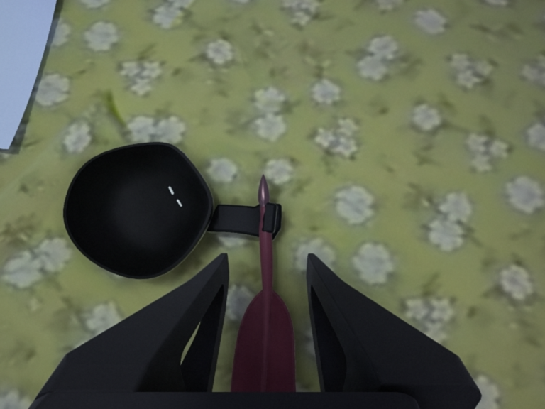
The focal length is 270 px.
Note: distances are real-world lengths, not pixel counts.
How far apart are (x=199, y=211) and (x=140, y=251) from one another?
3.8 centimetres

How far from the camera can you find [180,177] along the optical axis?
0.155m

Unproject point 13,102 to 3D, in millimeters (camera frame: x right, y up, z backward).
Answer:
(-161, 63, -167)

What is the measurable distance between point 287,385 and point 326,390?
0.159 ft

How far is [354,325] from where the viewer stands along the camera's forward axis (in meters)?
0.066

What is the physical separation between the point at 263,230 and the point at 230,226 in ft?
0.063

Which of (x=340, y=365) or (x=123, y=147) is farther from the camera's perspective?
(x=123, y=147)

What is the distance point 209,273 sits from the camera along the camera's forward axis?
100 mm

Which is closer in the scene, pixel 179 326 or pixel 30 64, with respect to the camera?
pixel 179 326

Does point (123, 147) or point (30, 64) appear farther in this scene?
point (30, 64)

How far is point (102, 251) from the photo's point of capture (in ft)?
0.454

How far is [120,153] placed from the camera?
0.474ft

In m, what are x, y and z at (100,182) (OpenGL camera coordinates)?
(-0.094, 0.012, -0.147)

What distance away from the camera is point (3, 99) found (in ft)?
0.551

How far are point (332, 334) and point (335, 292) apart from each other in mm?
32

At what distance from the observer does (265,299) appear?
0.137 m

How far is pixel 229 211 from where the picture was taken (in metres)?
0.147
